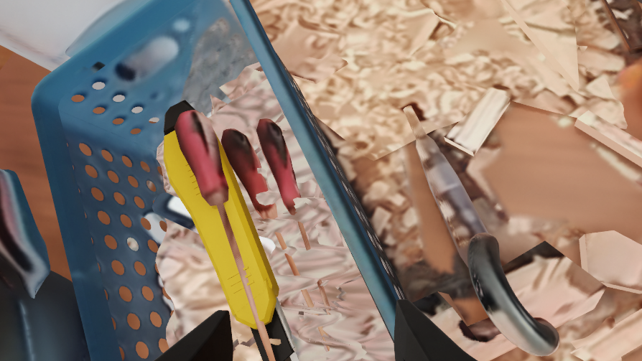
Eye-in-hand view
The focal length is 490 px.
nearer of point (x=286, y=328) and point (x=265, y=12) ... Point (x=286, y=328)
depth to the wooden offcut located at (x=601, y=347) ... 246 millimetres
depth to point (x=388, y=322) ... 174 millimetres
